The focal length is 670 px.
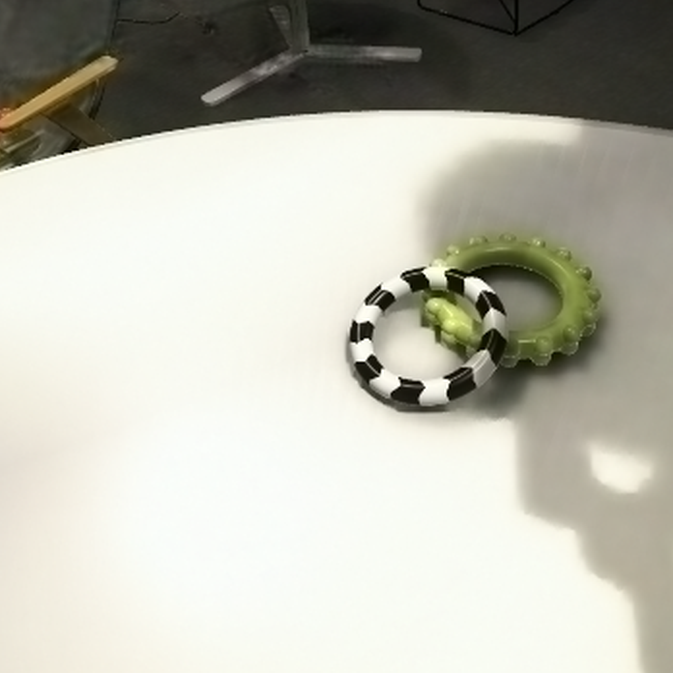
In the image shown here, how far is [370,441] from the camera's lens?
0.818ft

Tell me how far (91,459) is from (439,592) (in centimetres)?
13.3

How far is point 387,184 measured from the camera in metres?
0.348

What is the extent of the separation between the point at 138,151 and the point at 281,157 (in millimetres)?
89

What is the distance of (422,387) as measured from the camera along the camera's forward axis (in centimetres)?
24.8

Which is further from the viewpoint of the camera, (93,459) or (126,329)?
(126,329)

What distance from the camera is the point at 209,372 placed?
0.274 metres

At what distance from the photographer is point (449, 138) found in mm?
372

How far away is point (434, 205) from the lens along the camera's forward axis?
0.335 meters

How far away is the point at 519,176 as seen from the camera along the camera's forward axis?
34.5cm

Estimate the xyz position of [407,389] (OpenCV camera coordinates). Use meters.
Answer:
(0.024, 0.019, 0.250)

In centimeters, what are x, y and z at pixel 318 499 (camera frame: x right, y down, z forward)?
(-0.8, 5.6, 23.5)

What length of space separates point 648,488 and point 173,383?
0.569 ft

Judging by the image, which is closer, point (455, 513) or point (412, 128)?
point (455, 513)

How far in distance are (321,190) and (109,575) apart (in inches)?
8.42

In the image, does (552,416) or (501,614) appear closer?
(501,614)

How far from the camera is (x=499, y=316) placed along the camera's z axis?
25.4 centimetres

